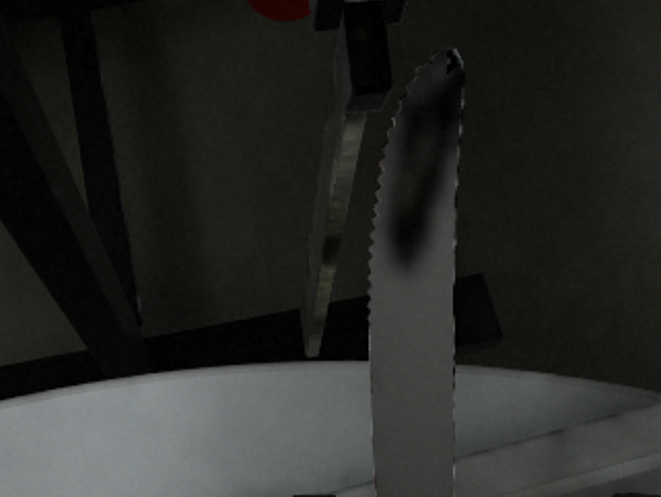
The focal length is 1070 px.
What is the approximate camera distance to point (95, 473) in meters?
0.31

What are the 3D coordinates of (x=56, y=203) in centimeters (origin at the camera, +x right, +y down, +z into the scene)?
(-12.9, -2.1, 49.9)

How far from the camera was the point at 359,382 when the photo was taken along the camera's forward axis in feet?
1.05

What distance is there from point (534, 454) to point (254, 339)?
0.68 meters

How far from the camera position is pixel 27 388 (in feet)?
3.06

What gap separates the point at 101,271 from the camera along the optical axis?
2.156ft

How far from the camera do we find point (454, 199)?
0.19m

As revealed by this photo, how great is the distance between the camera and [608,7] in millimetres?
1214

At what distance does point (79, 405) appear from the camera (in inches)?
12.31

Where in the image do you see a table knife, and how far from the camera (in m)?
[433, 143], 0.184 m

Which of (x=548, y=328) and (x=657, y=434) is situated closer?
(x=657, y=434)

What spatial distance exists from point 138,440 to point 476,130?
35.05 inches

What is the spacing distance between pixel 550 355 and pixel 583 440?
2.661ft

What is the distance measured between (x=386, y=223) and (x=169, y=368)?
775mm

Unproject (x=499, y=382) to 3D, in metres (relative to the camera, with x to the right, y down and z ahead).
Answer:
(0.050, 0.040, 0.323)

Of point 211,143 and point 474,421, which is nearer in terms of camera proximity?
point 474,421

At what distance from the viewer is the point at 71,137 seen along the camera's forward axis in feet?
3.69

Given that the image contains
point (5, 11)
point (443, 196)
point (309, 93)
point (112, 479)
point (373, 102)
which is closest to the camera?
point (443, 196)
